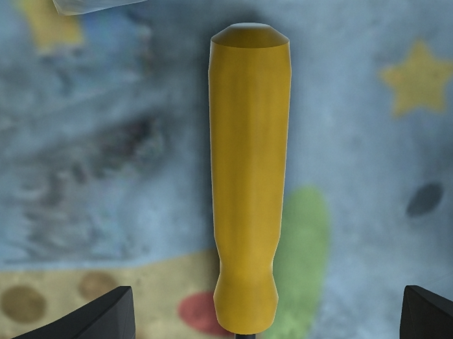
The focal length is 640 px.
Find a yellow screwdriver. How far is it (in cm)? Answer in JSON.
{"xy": [245, 71], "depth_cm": 14.9}
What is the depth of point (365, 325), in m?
0.204
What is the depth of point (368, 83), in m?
0.173
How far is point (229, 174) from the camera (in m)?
0.162
